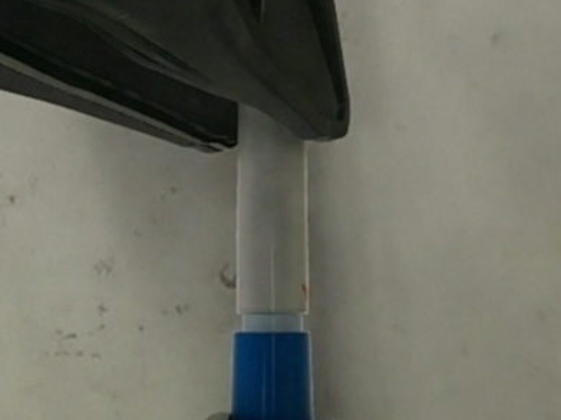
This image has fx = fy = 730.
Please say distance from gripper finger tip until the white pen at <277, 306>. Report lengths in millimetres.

18mm.

